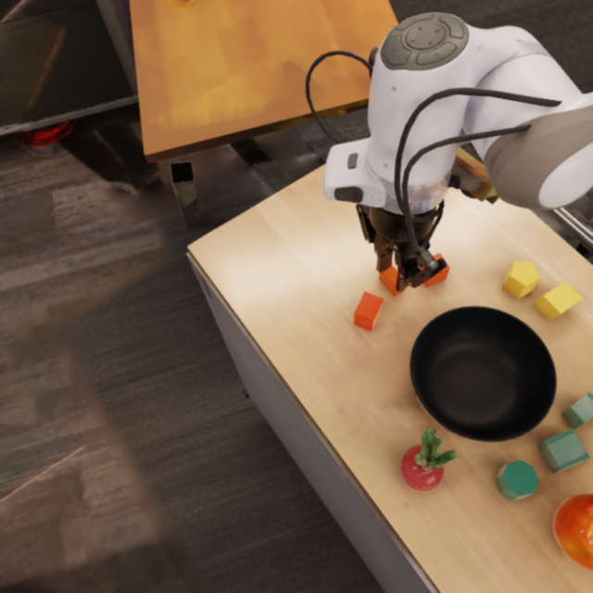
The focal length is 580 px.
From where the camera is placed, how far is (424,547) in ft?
2.177

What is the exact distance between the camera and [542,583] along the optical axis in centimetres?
64.0

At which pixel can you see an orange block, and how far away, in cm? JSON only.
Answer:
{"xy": [367, 303], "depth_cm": 76.9}

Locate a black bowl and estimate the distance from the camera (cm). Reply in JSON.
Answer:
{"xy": [478, 397], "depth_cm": 73.6}

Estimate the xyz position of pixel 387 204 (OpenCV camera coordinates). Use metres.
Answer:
(0.093, -0.094, 0.589)

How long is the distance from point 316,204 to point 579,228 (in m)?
0.399

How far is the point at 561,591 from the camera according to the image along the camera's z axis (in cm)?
63.5

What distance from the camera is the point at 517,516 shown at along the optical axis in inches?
26.49

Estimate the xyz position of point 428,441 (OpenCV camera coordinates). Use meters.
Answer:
(0.141, 0.155, 0.614)

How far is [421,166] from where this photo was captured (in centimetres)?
53.8

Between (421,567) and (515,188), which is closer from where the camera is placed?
(515,188)

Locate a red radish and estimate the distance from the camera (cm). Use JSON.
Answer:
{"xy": [426, 468], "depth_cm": 61.9}

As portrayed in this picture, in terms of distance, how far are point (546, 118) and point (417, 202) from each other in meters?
0.151

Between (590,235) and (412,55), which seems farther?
(590,235)

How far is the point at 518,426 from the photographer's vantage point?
689mm

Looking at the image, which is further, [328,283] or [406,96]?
[328,283]

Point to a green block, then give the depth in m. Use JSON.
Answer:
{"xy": [552, 448], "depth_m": 0.679}

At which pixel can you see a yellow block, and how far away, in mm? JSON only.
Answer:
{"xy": [550, 309], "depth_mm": 764}

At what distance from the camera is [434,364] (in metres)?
0.755

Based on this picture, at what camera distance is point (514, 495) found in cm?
65.8

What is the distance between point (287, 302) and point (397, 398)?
202 mm

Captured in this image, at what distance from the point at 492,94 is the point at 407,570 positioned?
594 millimetres
